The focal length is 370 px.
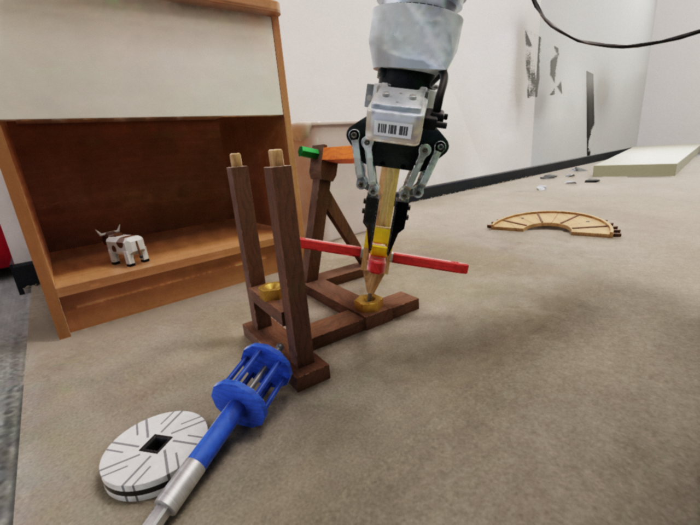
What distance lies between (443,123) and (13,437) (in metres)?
0.47

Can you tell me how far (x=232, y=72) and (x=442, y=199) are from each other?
99.2 cm

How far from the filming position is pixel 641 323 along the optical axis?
16.86 inches

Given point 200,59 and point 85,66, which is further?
point 200,59

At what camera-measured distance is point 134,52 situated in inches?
19.68

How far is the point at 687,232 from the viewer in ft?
2.49

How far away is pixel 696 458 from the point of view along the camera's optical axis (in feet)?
0.83

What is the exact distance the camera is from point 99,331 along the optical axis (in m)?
0.52

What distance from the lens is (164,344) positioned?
1.539 ft

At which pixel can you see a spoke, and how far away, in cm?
(448,264), 45.8 cm

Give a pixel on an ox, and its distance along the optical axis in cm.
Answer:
(116, 248), 56.8 cm

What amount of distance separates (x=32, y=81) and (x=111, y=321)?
1.051ft

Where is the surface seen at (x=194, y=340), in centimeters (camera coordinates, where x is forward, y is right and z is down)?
(47.1, -19.6, 9.9)

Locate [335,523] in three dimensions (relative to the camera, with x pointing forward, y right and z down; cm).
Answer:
(22.8, -0.9, 15.9)

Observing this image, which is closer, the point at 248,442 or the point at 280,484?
the point at 280,484

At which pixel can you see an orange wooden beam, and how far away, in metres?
(333, 152), 0.532 metres

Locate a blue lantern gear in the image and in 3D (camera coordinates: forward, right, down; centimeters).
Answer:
[241,411], at (29.7, -8.6, 11.8)

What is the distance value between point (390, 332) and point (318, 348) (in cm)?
9.0

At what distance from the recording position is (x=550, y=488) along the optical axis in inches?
9.43

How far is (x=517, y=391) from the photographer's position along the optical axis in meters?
0.33

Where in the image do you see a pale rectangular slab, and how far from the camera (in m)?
(633,165), 1.632 m

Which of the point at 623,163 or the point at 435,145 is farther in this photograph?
the point at 623,163
